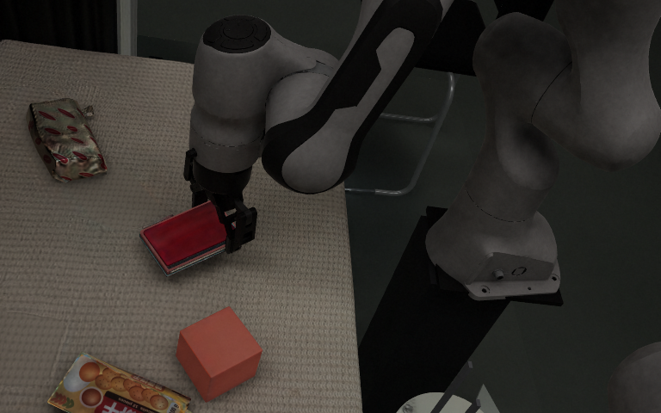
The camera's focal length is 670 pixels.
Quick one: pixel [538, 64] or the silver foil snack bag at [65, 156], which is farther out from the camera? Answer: The silver foil snack bag at [65, 156].
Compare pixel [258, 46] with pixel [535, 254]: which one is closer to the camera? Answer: Pixel [258, 46].
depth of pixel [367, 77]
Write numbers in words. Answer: Six hundred twenty-eight millimetres.
